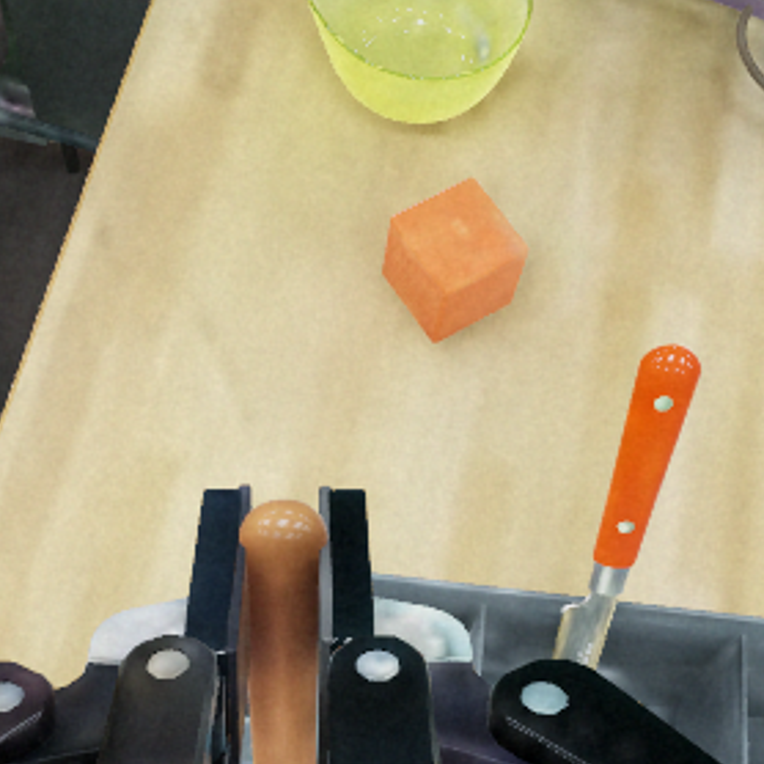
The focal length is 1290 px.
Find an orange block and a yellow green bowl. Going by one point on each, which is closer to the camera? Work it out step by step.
Orange block: pixel (446, 248), depth: about 62.7 cm
Yellow green bowl: pixel (413, 45), depth: about 74.0 cm
Comparison: 62.7 < 74.0
Answer: orange block
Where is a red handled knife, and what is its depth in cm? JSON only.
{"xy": [680, 372], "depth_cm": 37.7}
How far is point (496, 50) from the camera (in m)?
0.720
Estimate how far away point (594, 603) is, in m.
0.446
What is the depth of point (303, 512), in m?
0.172
